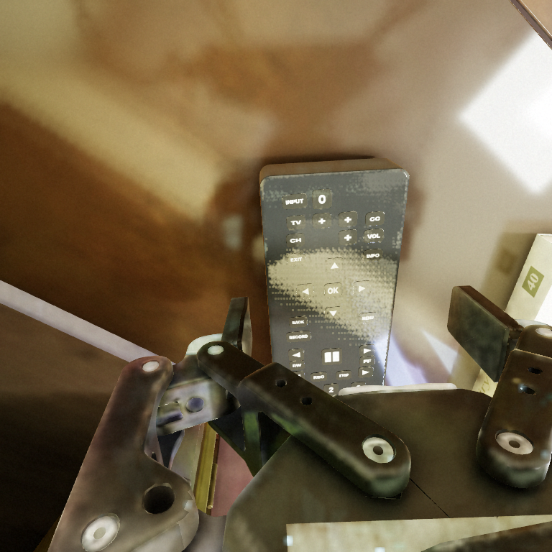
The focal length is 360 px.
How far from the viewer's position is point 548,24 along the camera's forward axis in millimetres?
137

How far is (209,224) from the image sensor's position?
0.555 feet

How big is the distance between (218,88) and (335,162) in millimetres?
54

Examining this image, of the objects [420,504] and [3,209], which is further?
[3,209]

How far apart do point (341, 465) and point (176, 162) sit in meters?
0.133

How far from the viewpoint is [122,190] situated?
0.160m

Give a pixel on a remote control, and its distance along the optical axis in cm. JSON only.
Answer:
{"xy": [359, 226], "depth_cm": 14.4}

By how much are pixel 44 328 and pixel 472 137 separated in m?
0.222

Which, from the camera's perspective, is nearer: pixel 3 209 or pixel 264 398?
pixel 264 398

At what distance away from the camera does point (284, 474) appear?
0.239 ft

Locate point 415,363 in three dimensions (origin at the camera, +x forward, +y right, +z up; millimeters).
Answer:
(213, 82, -51)

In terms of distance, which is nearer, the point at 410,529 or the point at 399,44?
the point at 410,529

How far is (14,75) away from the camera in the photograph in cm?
13.9

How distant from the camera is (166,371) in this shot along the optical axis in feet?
0.335

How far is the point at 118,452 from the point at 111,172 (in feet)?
0.395

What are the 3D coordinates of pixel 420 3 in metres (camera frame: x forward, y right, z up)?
(0.132, 0.052, 0.099)

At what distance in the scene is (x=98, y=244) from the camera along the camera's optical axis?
172mm

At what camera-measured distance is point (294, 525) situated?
0.063m
